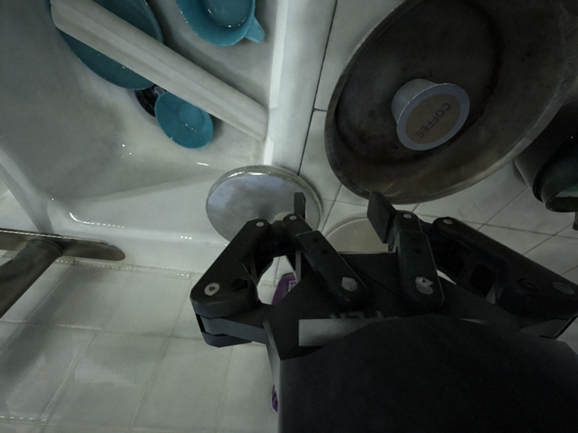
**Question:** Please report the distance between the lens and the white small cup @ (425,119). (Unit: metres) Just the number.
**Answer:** 0.172

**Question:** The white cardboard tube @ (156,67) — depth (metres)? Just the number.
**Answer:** 0.298

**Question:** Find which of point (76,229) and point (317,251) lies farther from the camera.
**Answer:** point (76,229)

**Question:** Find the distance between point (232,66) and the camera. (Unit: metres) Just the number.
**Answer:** 0.353

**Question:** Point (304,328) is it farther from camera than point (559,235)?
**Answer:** no

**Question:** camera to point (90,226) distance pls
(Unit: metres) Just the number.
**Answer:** 0.372

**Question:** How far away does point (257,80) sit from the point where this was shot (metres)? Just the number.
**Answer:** 0.360

